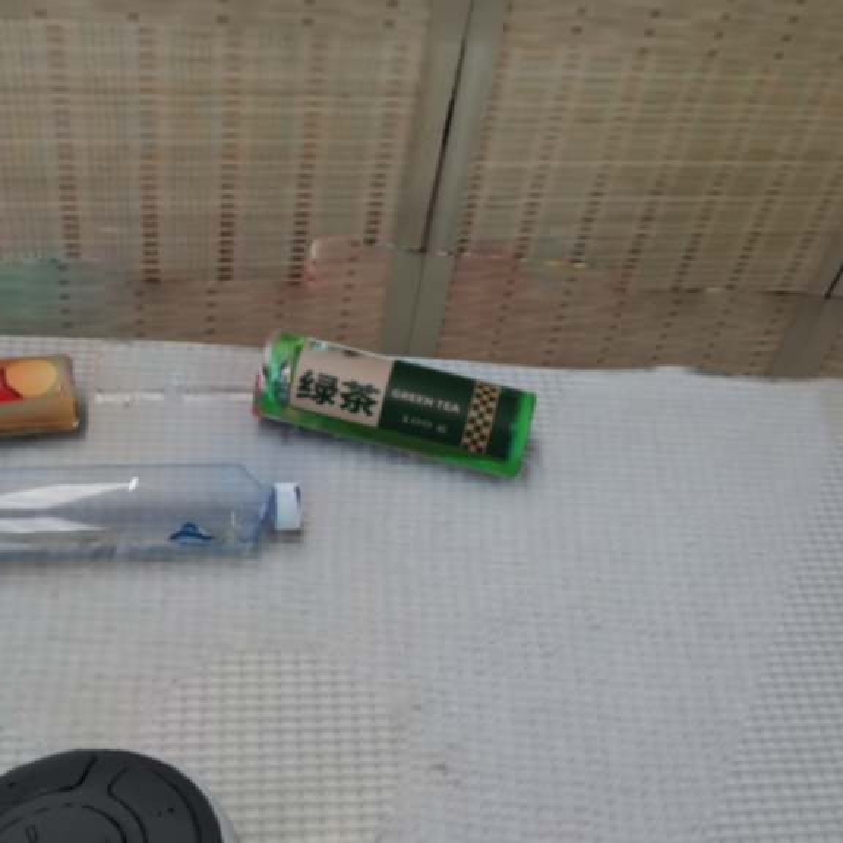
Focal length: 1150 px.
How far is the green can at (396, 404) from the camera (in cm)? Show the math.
Actual size ≈ 19.0 cm
Edge pixels: (267, 372), (528, 437)
Size in the image = sqrt((528 - 267)^2 + (437 - 372)^2) = 269 px
Distance from the camera = focal length * actual size / size in the image = 1150 * 19.0 / 269 = 81.2 cm
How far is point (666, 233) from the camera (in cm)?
112.9
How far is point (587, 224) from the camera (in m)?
1.097
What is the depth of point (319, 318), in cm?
111.0
